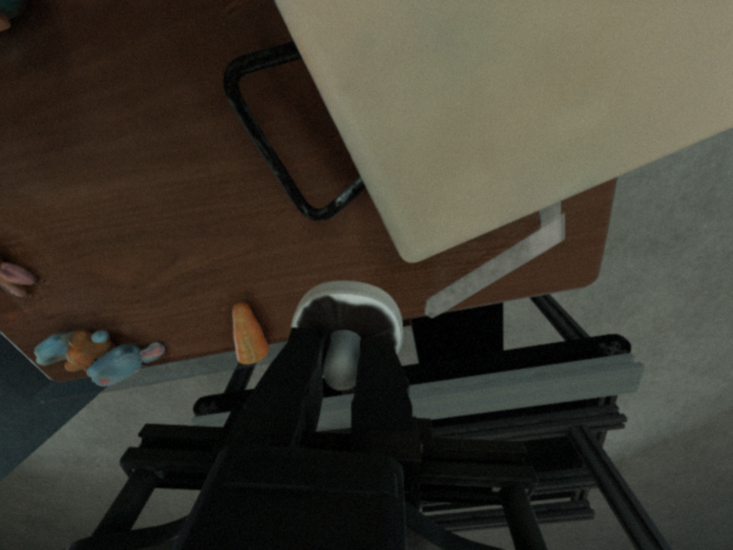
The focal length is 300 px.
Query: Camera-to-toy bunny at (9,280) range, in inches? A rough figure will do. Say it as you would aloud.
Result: Ten inches
